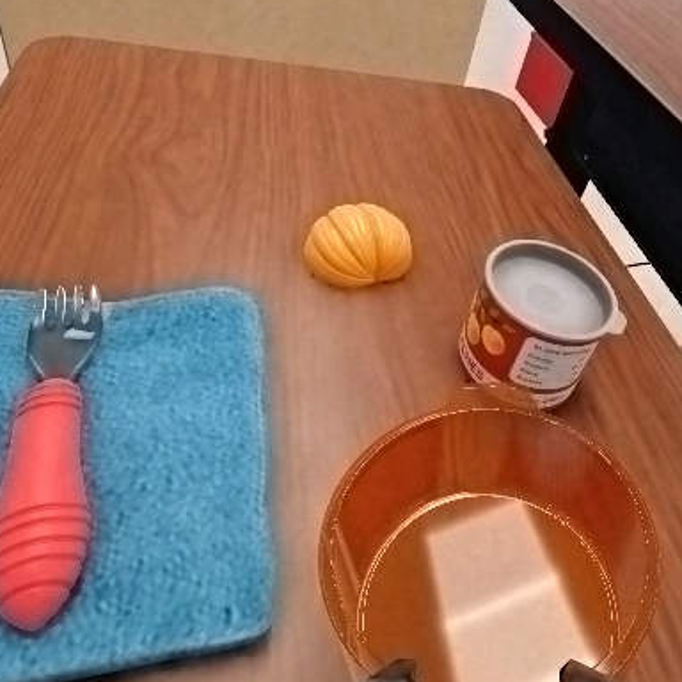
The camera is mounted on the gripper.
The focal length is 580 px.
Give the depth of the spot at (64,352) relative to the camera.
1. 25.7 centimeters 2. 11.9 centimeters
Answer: 1
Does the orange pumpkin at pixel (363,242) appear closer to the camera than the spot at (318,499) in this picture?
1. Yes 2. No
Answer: 2
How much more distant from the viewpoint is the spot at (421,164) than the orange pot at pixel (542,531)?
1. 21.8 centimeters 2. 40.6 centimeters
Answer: 1
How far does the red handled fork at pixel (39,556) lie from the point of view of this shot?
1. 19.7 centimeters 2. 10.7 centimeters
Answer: 1
